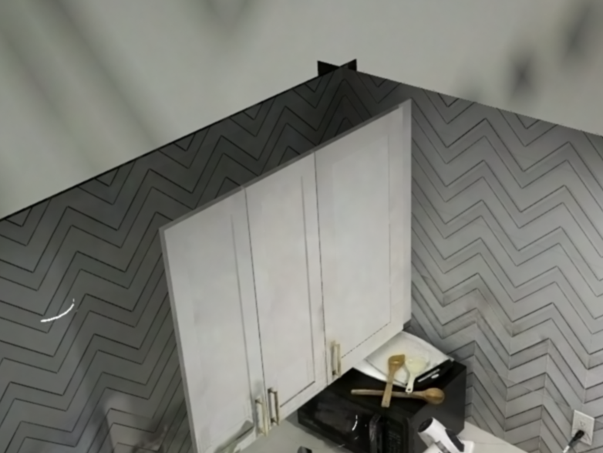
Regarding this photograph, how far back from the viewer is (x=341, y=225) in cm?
317.6

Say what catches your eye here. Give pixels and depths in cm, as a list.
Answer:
- wall outlet (584, 422): 330.8 cm

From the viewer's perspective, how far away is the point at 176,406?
333.2 centimetres

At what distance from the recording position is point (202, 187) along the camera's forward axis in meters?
3.10

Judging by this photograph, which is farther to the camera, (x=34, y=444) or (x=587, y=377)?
(x=587, y=377)

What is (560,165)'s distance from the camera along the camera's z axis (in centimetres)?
296.6

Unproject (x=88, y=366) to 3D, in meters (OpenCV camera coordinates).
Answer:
(-0.660, 0.435, 2.970)

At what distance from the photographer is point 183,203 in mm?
3062

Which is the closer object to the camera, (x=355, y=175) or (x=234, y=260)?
(x=234, y=260)

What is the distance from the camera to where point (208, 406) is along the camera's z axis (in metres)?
2.96

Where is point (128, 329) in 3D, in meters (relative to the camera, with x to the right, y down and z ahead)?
(-0.550, 0.326, 3.049)

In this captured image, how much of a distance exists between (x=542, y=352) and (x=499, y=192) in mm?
600

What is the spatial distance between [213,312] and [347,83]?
107.3 centimetres

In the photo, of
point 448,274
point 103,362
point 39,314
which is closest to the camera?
point 39,314

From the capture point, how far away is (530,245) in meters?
3.17

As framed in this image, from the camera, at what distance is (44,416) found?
114.09 inches

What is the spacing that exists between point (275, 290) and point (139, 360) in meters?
0.52

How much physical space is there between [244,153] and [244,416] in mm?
863
